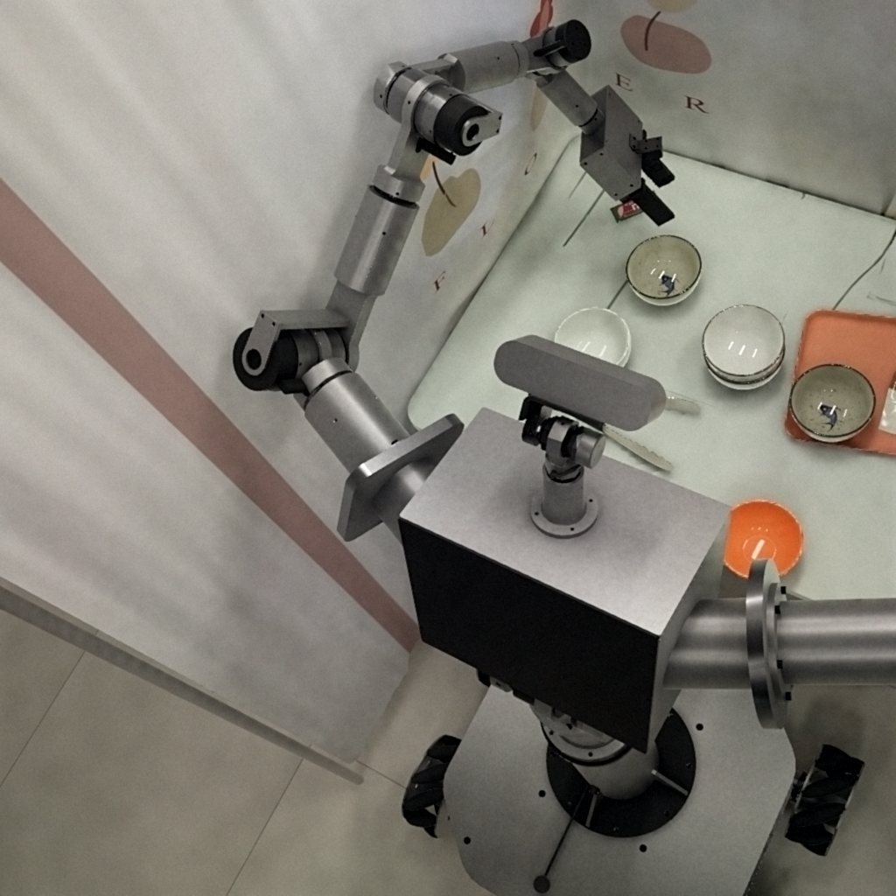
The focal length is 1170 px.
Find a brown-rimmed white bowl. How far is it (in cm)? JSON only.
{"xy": [729, 342], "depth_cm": 172.2}
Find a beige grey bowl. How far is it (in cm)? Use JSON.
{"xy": [680, 262], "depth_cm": 182.1}
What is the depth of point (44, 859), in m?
2.475
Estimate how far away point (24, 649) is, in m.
2.696
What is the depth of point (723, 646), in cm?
113.0
